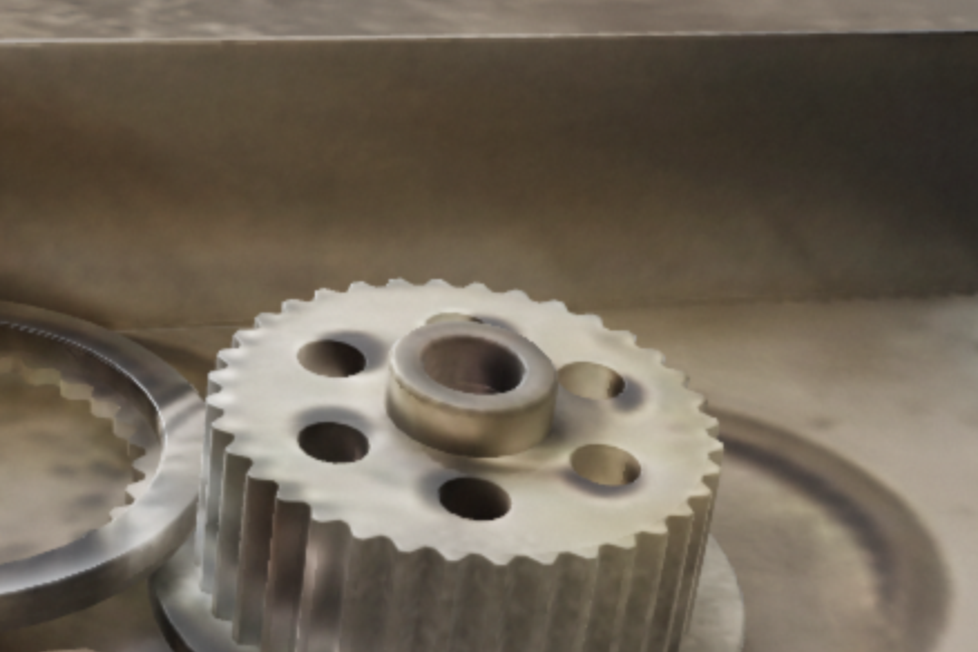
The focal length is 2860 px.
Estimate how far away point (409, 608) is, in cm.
44.9
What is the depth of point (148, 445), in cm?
51.6
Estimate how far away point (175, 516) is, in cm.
48.6
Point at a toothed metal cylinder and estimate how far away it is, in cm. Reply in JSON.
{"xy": [436, 525], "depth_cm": 45.0}
